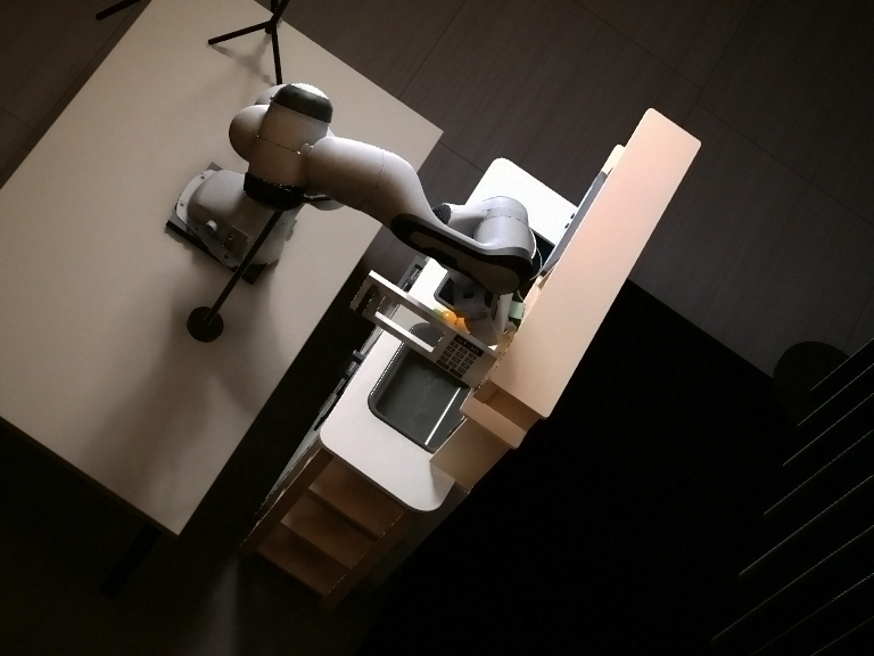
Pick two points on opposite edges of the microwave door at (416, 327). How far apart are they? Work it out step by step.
Actual span ≈ 26.6 cm
Edges: (359, 289), (486, 373)
Apparent span = sqrt((486 - 359)^2 + (373 - 289)^2) = 152 px
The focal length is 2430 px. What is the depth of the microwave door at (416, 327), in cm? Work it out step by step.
Distance = focal length * actual span / apparent span = 2430 * 26.6 / 152 = 425.2 cm
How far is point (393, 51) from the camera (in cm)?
563.4
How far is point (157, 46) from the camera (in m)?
4.849
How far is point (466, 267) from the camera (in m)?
4.091
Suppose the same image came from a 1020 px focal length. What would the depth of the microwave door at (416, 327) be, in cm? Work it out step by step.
Distance = focal length * actual span / apparent span = 1020 * 26.6 / 152 = 178.5 cm
